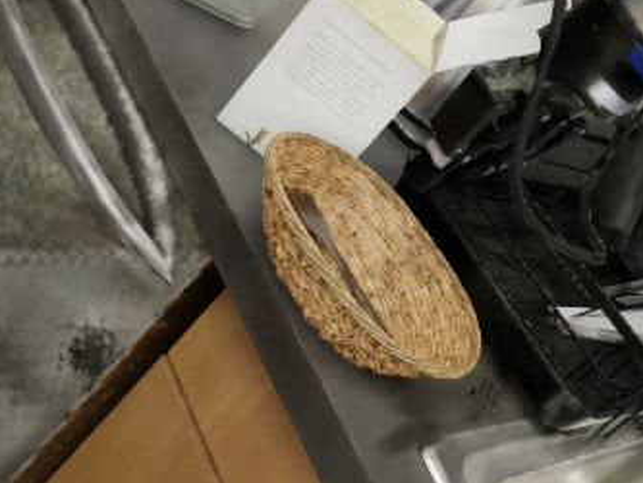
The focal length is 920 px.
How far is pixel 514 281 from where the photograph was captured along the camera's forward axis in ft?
3.00

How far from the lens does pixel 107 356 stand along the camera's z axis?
2.614 feet

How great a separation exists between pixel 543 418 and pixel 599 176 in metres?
0.35

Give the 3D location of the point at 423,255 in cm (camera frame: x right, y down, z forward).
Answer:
(8.2, 1.0, 74.1)

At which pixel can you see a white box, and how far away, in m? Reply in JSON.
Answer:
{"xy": [360, 43], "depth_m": 0.722}

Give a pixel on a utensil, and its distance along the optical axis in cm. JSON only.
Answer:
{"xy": [304, 199], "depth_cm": 73.8}

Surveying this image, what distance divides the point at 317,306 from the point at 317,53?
214 millimetres

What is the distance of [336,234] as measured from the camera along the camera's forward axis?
0.76m

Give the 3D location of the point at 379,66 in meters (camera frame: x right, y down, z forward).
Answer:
(0.047, -0.141, 0.728)

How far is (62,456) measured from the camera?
0.89 m

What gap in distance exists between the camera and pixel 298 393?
0.65 metres

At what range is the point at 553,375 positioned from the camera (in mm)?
745

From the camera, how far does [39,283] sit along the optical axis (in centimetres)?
86.7

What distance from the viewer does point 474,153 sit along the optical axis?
1.919 feet
